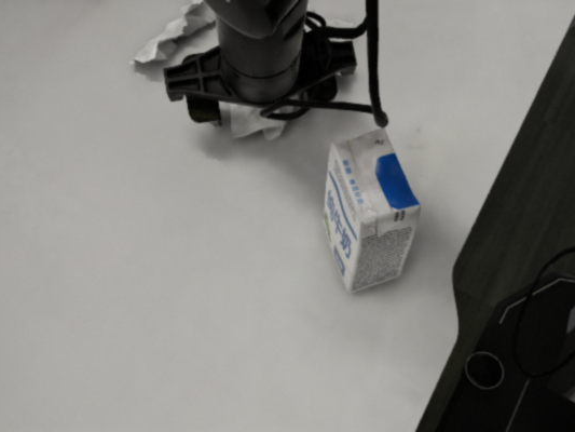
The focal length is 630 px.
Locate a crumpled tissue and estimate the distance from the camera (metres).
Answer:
(194, 11), 0.601 metres

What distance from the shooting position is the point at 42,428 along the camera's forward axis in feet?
1.417

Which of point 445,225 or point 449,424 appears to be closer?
point 445,225

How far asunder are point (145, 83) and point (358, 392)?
13.40 inches

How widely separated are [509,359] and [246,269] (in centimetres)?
72.5

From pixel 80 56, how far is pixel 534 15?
44.4cm

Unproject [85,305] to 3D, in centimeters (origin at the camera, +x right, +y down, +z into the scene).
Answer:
(-15.2, 6.7, 47.7)

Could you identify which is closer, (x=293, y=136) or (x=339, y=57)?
(x=339, y=57)

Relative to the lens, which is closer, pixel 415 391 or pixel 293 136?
pixel 415 391

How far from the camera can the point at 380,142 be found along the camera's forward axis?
1.349ft

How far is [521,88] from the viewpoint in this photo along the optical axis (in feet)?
1.878

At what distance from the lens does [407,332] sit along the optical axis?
45.9cm

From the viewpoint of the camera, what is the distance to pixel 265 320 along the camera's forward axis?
1.531ft

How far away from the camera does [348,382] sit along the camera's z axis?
44.1cm

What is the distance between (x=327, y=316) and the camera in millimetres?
466

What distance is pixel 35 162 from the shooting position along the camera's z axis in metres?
0.546

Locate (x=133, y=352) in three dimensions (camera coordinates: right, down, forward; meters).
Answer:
(-0.111, 0.099, 0.457)

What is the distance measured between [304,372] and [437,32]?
1.169ft
